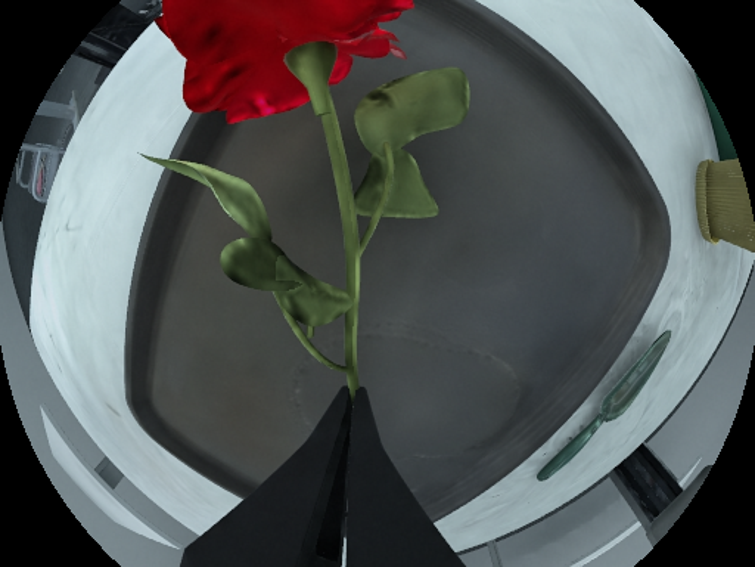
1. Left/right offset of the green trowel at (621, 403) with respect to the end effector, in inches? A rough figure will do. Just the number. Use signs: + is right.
9
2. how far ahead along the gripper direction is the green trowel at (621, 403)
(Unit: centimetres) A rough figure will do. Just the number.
2
